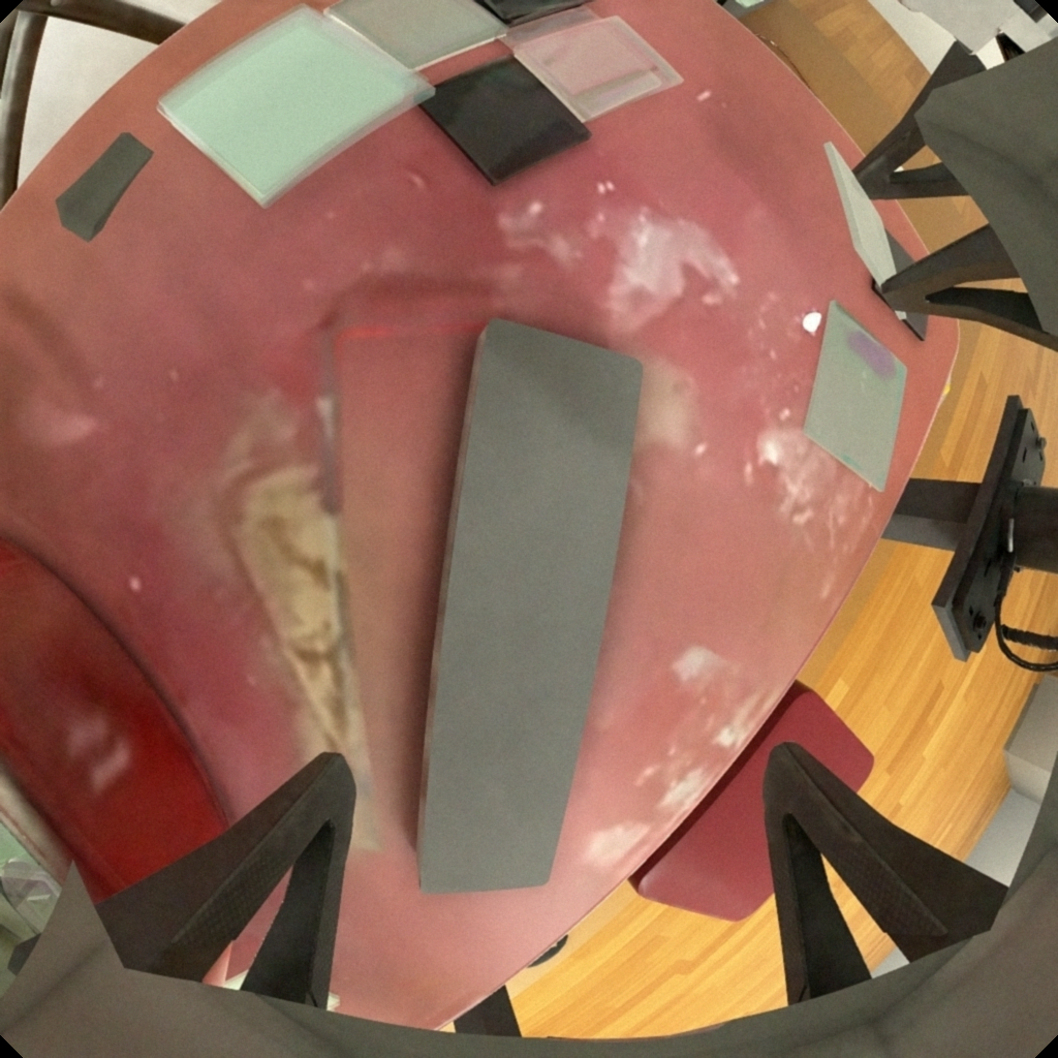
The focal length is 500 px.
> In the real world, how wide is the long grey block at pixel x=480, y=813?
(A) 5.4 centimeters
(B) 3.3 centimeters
(A)
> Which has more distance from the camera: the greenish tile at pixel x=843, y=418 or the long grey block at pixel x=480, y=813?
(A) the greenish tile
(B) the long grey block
(A)
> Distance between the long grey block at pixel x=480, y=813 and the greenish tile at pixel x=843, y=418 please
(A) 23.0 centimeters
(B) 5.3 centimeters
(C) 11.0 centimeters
(A)
